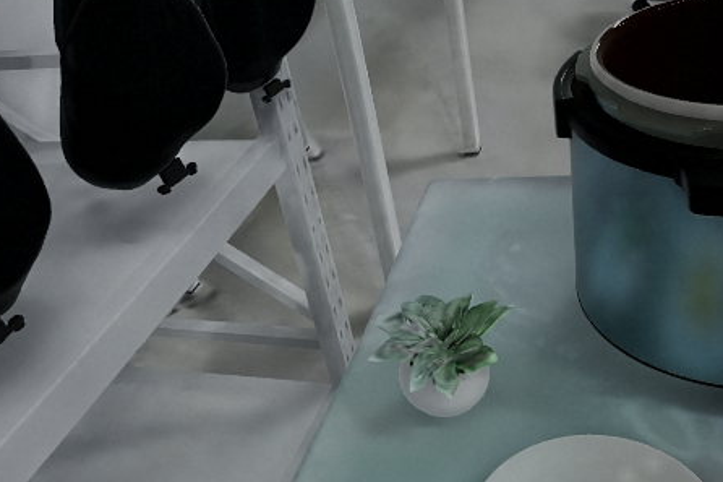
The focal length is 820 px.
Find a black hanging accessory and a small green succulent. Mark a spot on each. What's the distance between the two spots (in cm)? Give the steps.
Black hanging accessory: at (140, 111), depth ≈ 72.1 cm
Small green succulent: at (459, 374), depth ≈ 58.8 cm
Difference in the image plane ≈ 34.5 cm
Depth difference = 72.1 - 58.8 = 13.3 cm
Distance = √(difference in the image plane² + depth difference²) = √(34.5² + 13.3²) = 37.0 cm
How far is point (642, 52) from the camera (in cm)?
63.3
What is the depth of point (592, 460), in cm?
54.5
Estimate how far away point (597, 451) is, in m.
0.547
